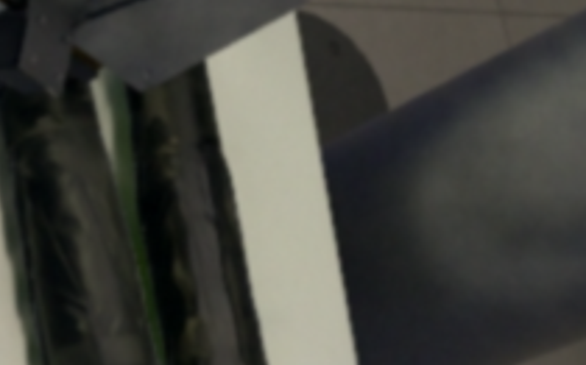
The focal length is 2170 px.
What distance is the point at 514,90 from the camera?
107.3cm

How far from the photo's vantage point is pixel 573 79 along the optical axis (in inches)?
40.96

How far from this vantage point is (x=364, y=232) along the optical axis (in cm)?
113.5

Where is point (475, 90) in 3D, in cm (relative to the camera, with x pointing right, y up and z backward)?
(9.3, 4.7, -110.2)

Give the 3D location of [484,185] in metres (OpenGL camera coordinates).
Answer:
(0.095, -0.001, -1.075)

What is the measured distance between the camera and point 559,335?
1116 millimetres

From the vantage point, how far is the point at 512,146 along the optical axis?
3.485 feet

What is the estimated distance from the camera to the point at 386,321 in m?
1.14

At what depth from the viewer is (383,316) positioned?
1141mm

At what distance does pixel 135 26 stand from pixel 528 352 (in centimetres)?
37.6

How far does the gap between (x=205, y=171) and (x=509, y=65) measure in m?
0.20

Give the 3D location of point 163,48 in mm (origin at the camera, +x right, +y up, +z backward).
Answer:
(-52, 53, -864)

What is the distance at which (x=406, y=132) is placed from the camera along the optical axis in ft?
3.72

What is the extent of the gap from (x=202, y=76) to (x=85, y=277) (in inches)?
5.01

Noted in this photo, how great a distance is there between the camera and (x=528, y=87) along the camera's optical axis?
1.06m
